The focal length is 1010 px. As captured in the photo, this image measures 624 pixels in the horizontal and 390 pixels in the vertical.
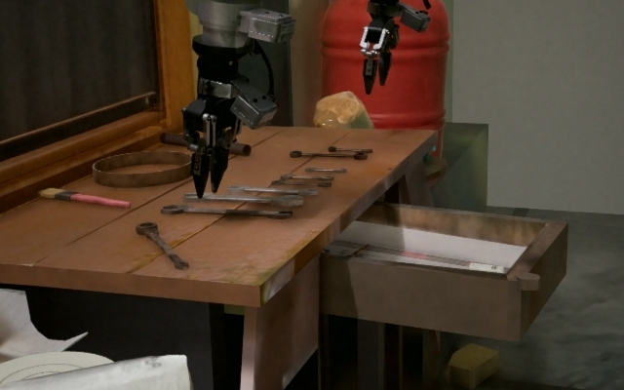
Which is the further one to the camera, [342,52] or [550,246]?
[342,52]

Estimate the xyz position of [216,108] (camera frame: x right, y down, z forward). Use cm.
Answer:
(-11.6, -10.5, 123.7)

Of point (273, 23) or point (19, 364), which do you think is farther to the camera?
point (273, 23)

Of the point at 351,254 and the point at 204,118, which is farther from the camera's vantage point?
the point at 351,254

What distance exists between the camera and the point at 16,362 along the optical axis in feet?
3.51

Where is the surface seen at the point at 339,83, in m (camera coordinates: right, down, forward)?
(0.063, -0.254, 2.308)

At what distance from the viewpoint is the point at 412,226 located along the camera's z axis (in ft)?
5.11

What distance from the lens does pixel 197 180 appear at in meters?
1.27

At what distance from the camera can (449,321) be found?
1283mm

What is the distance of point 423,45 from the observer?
2255 mm

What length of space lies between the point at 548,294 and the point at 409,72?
3.201ft

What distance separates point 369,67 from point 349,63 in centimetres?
57.8

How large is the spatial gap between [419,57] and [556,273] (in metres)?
0.94

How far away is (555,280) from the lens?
141.7 centimetres

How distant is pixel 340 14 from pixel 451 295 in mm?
1143

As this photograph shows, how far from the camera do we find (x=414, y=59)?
88.90 inches

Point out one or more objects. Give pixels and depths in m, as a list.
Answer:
- large brown spanner (276, 214): 1.311 m
- pink paint brush (88, 199): 1.431 m
- bright medium spanner (235, 189): 1.455 m
- brown ring (153, 175): 1.511 m
- dark ring spanner (148, 232): 1.253 m
- wooden tool drawer (384, 287): 1.310 m

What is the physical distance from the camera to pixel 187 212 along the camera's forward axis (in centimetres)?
135.8
